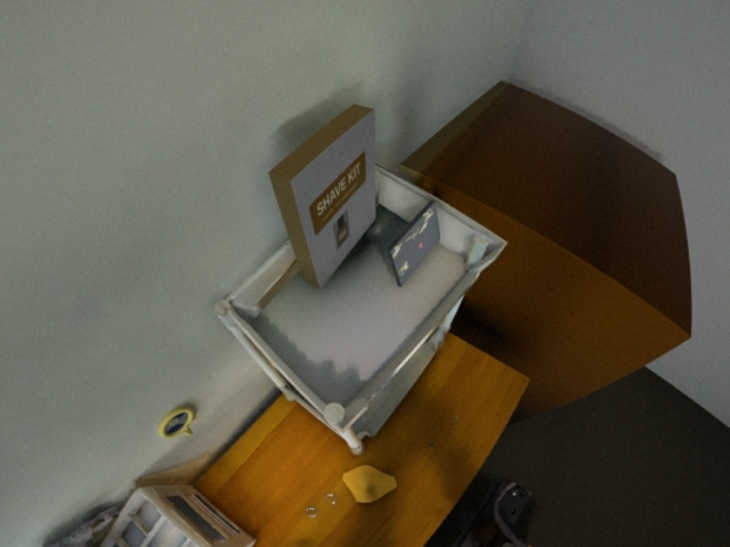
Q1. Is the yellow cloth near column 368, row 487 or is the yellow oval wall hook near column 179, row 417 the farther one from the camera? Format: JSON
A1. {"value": "yellow cloth"}

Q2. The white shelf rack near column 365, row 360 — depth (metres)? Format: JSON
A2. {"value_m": 0.354}

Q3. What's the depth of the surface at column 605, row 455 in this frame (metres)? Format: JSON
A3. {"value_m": 1.062}

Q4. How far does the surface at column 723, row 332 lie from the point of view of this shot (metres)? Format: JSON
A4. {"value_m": 0.803}

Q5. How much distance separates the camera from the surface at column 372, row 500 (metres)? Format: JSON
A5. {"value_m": 0.472}

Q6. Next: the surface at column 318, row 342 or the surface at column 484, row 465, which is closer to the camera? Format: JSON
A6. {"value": "surface at column 318, row 342"}

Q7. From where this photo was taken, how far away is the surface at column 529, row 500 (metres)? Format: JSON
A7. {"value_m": 1.002}

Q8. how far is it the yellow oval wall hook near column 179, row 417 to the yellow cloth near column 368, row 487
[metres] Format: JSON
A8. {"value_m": 0.337}

